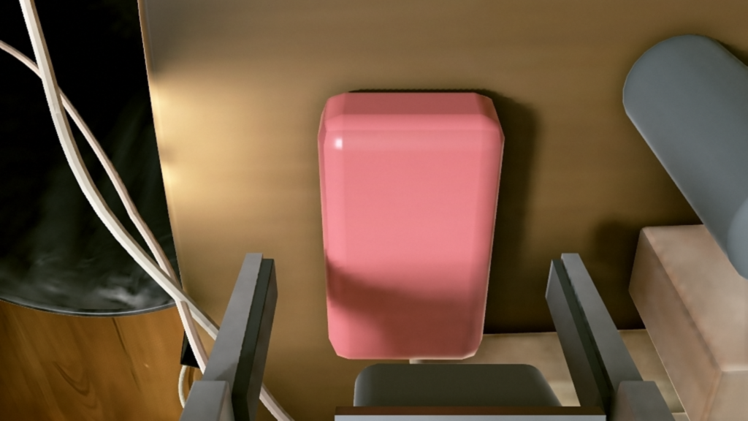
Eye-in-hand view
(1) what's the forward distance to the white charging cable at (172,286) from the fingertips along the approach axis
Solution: 2.4 cm
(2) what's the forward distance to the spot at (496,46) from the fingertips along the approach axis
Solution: 2.9 cm
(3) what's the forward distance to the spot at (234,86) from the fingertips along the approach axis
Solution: 3.0 cm
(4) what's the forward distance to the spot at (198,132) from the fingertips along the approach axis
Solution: 3.0 cm
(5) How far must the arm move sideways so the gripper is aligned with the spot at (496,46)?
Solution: right: 2.1 cm
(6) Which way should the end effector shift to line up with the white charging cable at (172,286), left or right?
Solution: left
